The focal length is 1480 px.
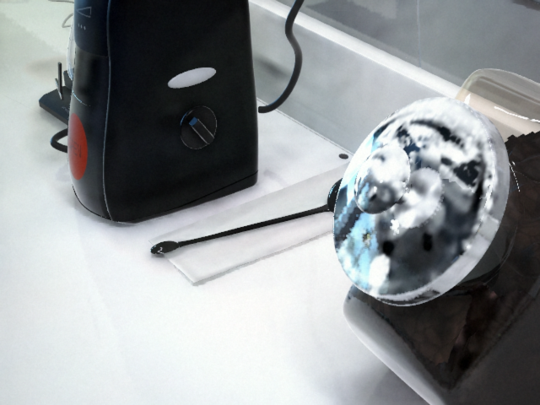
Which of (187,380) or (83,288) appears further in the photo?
(83,288)

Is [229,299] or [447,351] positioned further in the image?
[229,299]

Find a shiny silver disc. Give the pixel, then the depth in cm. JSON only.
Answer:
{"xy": [458, 179], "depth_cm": 86.8}

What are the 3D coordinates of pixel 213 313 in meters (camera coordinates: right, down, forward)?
(-0.042, 0.083, 1.101)

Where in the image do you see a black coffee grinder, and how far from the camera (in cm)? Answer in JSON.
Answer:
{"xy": [170, 104], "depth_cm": 121.0}

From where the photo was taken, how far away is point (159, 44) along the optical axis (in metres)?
1.189

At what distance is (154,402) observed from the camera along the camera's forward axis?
3.283ft

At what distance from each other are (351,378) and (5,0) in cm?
97.7

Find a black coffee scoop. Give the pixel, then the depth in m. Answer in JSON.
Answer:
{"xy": [331, 206], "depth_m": 1.232}

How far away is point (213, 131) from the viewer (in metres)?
1.237

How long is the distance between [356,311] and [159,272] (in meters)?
0.258

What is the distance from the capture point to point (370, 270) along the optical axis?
89.7 centimetres

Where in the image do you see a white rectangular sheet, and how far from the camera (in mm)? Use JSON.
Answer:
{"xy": [195, 262], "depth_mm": 1170}

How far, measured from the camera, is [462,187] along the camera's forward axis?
2.834 feet

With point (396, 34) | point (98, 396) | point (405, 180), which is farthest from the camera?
point (396, 34)

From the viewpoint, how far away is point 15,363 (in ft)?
3.475

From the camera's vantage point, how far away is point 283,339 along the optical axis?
1061 mm

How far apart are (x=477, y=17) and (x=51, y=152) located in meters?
0.454

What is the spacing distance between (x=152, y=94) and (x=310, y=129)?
0.239 metres

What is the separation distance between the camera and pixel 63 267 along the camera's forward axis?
3.886 ft

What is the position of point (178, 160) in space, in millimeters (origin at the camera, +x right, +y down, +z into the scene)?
(-76, -35, 1232)
